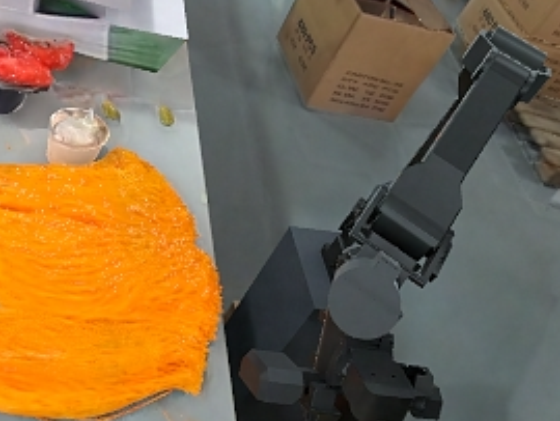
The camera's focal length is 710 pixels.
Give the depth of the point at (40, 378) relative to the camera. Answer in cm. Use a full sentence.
The picture puts the point at (40, 378) at a depth of 68 cm.

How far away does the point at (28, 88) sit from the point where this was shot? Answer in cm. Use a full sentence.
The point at (28, 88) appears at a camera distance of 91 cm.

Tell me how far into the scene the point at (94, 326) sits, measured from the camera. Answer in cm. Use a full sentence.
Along the camera's viewing axis, the point at (94, 326) is 75 cm out.

